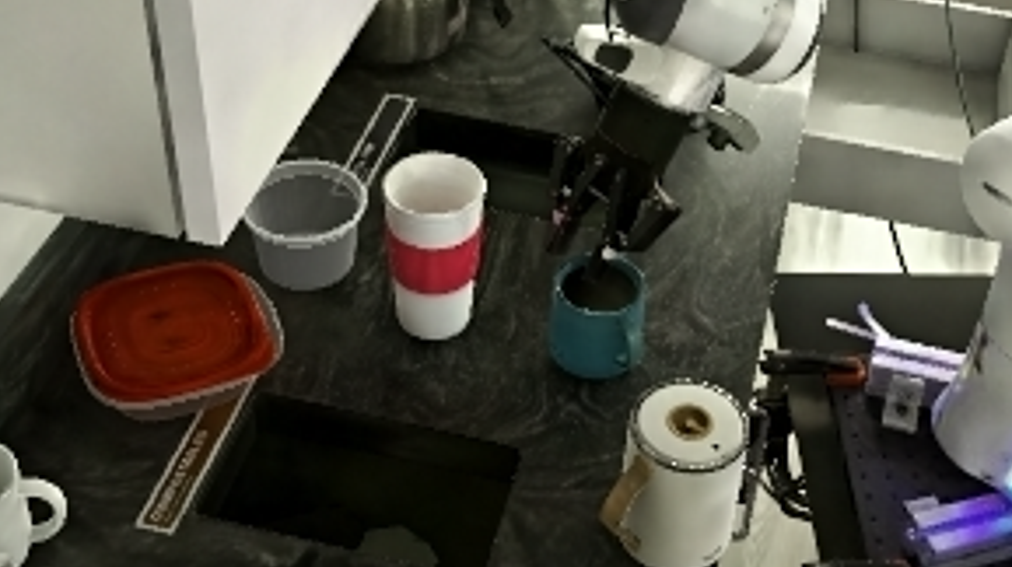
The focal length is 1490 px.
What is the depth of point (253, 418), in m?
1.32
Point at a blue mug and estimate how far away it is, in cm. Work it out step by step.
Location: (611, 306)
Edges: (549, 315), (644, 315)
Size in pixels = 644 − 549 = 95 px
Physical size ≈ 8.4 cm
Distance = focal length × physical size ÷ size in pixels = 1490 × 8.4 ÷ 95 = 131.7 cm
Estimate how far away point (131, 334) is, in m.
1.28
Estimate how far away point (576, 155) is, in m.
1.35
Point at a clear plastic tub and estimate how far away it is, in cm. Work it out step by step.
Location: (292, 243)
Edges: (287, 286), (315, 161)
Size in pixels = √((315 − 287)² + (286 − 161)²) = 128 px
Physical size ≈ 12.8 cm
Distance = focal length × physical size ÷ size in pixels = 1490 × 12.8 ÷ 128 = 149.0 cm
